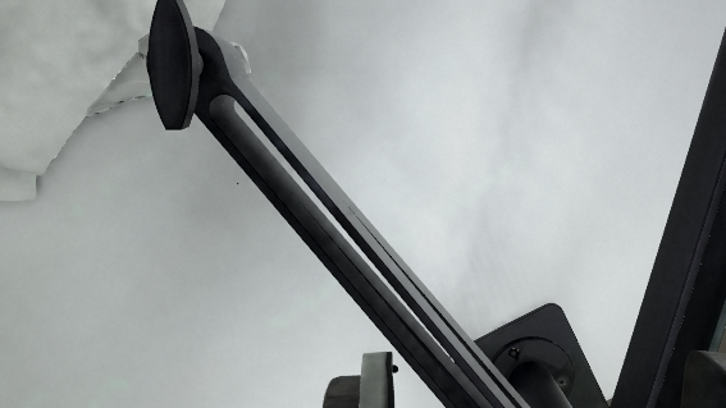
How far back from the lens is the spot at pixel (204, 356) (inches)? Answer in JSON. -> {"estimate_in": 19.2}
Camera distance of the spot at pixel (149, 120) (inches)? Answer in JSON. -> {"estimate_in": 18.2}
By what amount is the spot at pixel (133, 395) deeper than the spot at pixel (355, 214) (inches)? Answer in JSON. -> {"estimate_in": 8.3}
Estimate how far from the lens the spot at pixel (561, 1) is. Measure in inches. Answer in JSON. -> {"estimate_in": 17.8}
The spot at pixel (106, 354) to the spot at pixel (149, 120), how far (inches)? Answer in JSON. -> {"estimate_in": 6.1}
